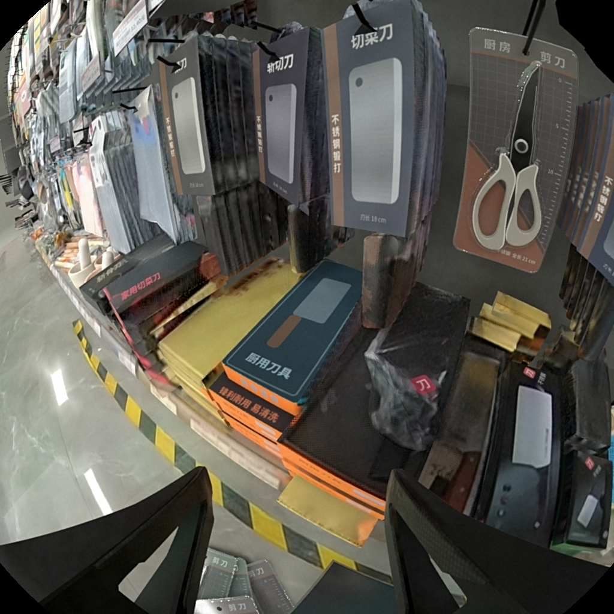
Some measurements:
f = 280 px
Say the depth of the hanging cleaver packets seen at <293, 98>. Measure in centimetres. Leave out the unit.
23.1
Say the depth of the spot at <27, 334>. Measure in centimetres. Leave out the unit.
77.4
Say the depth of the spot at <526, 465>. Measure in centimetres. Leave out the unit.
22.7
